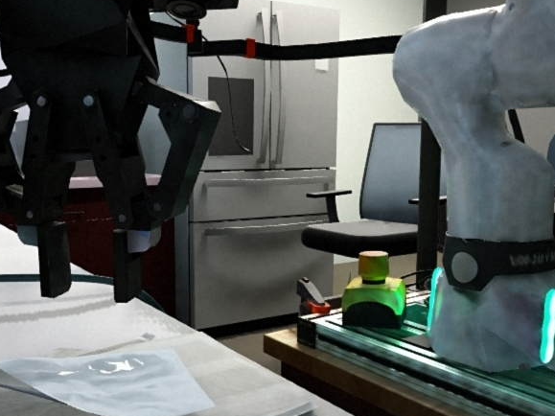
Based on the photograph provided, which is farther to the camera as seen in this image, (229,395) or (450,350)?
(450,350)

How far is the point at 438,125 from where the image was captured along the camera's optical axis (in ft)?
2.33

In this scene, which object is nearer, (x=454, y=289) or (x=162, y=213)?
(x=162, y=213)

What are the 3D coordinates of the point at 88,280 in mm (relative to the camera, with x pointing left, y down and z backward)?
(220, 84, -702)

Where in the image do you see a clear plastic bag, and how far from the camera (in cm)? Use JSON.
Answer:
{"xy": [163, 373], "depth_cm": 41.2}

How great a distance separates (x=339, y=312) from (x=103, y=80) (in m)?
0.68

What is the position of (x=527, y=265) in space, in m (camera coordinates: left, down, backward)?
(-0.262, 0.061, -0.670)

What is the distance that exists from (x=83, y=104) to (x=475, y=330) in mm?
535

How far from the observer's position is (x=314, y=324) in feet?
2.80

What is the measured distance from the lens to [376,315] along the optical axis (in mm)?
827

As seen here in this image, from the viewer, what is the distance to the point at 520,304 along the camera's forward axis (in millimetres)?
672

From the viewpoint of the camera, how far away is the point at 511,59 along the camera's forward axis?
0.65 metres

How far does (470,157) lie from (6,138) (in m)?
0.50

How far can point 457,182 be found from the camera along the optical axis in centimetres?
70.0

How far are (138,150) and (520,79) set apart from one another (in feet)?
1.55

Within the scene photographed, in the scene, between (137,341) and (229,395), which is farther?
(137,341)

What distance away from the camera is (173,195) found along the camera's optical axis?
11.28 inches

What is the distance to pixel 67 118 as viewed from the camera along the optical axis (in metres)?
0.29
